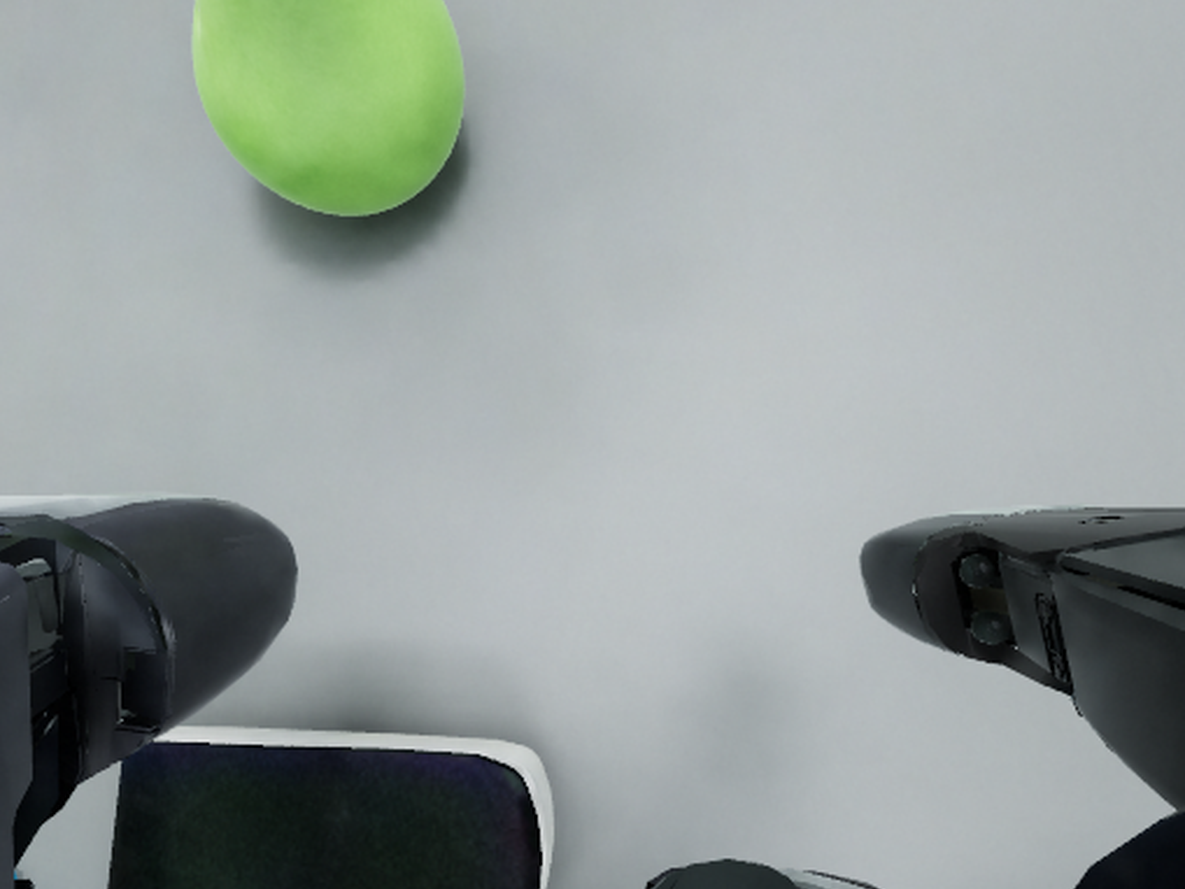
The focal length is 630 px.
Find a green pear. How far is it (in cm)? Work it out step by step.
Position in the image: (320, 54)
Endpoints: (195, 2), (444, 2)
Span in pixels = 444 − 195 = 249 px
Physical span ≈ 6.0 cm
Depth = focal length × physical span / span in pixels = 630 × 6.0 / 249 = 15.2 cm
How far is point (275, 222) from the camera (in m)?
0.212
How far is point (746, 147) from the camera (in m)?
0.201
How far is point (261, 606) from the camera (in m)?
0.086
